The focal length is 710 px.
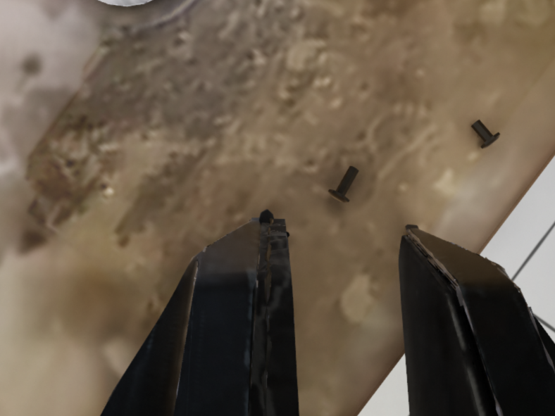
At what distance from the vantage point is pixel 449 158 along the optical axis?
138 mm

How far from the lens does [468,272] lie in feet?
0.26

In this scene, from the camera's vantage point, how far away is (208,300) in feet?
0.23

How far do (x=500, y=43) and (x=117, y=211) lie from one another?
0.08 meters

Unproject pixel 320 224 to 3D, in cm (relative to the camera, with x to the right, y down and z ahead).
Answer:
(0.8, 0.3, 14.0)

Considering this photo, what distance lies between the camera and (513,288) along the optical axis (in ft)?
0.25

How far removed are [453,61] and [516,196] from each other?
2.9 cm

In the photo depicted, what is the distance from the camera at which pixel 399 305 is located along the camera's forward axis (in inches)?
5.58

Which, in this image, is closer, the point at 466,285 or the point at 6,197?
the point at 466,285

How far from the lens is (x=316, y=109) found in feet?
0.45

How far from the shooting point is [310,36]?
5.31 inches

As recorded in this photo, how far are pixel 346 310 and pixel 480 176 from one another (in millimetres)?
37

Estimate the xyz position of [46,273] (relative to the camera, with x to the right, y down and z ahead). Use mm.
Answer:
(-45, 13, 141)

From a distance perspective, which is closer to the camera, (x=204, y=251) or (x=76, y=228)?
(x=204, y=251)

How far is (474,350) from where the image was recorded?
6.9 cm

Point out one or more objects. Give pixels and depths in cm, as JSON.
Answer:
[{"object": "tiny dark screw", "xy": [350, 174], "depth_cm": 13.6}]
